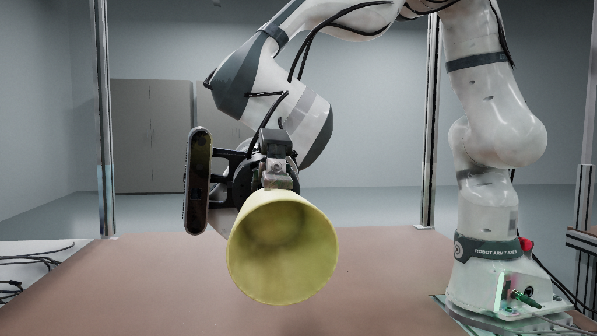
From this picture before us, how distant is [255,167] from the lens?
1.453ft

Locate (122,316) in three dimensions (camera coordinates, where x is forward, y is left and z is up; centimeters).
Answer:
(80.9, 35.7, -30.1)

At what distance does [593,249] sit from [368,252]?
890mm

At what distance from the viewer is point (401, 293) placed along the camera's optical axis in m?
0.929

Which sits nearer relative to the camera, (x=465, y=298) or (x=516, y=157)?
(x=516, y=157)

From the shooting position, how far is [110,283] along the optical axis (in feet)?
3.192

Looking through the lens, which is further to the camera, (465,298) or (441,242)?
(441,242)

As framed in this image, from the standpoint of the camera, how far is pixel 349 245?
1.287m

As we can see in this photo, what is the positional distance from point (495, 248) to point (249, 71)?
1.882 feet

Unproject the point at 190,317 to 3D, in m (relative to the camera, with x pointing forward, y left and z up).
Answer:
(0.806, 0.217, -0.302)

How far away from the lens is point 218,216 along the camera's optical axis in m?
0.493

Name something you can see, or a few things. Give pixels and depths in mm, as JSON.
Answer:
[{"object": "yellow cup", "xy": [276, 246], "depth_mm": 351}]

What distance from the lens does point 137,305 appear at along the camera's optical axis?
85.6cm

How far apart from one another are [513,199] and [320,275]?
62.2 cm

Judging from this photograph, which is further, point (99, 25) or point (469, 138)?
point (99, 25)

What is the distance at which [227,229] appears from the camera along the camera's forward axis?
49.7cm

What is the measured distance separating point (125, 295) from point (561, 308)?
36.03 inches

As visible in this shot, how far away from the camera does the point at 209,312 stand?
0.829 m
